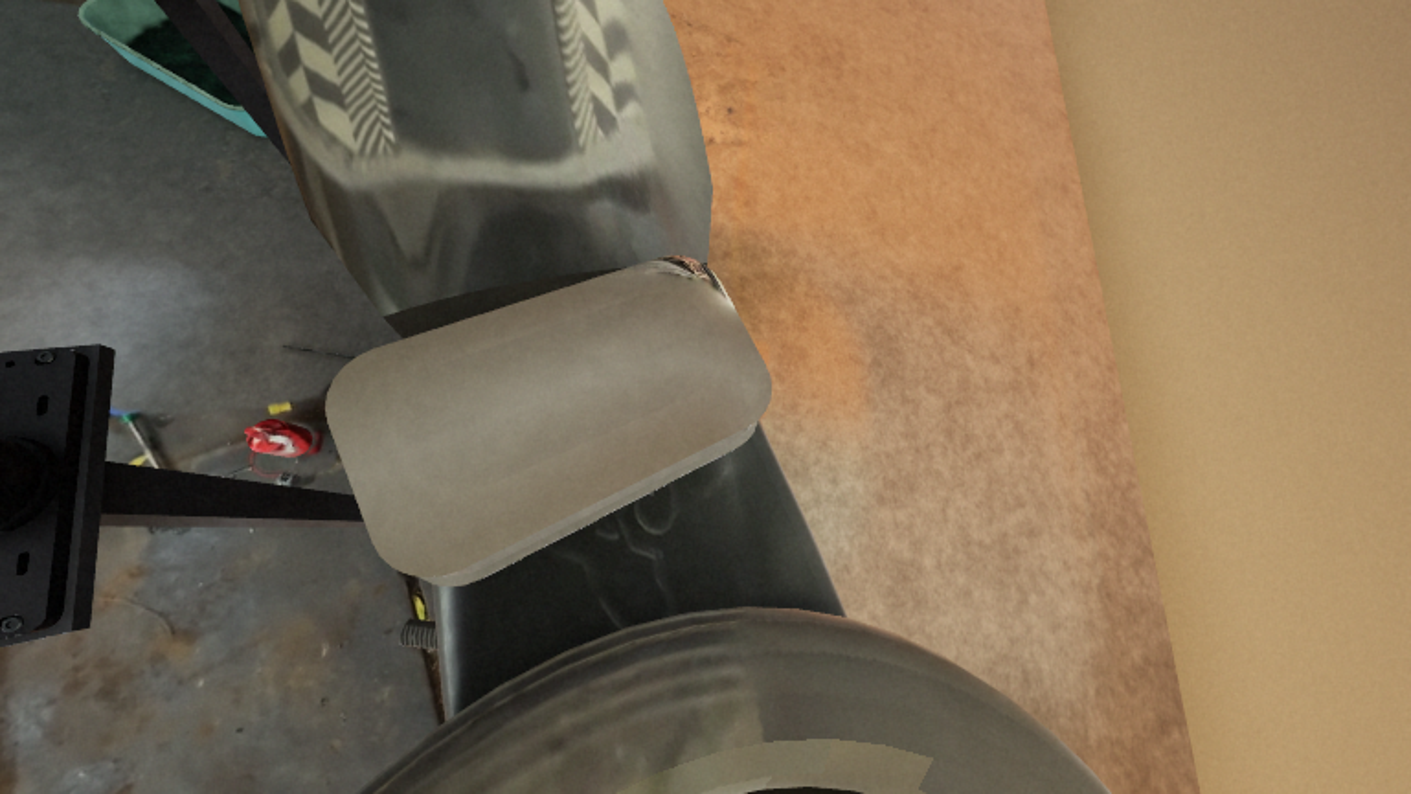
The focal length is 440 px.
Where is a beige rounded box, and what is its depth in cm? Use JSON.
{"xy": [500, 442], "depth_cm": 17.9}
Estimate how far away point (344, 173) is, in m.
0.234
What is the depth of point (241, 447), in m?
0.983
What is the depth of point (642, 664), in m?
0.208
